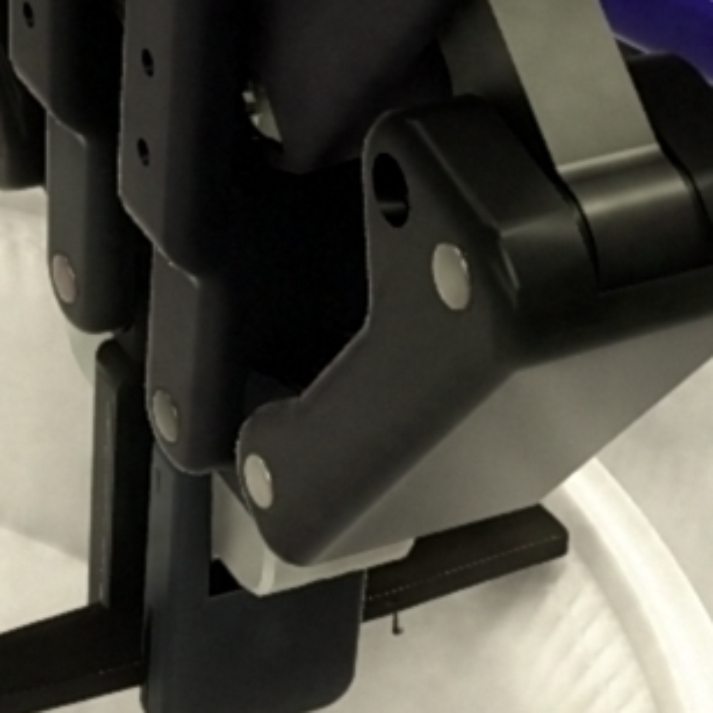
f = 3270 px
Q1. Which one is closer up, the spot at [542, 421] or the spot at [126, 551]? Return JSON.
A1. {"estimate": "spot at [542, 421]"}

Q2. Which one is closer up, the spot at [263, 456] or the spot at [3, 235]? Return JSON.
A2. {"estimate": "spot at [263, 456]"}

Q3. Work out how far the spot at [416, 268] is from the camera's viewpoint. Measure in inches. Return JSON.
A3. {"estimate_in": 9.8}

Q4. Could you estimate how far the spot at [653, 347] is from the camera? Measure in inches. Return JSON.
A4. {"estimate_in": 9.9}

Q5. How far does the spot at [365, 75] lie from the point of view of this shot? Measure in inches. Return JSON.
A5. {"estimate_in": 10.3}

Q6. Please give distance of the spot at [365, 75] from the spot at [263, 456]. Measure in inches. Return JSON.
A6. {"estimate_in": 1.5}

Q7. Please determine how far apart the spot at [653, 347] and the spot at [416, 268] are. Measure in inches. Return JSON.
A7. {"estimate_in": 0.8}

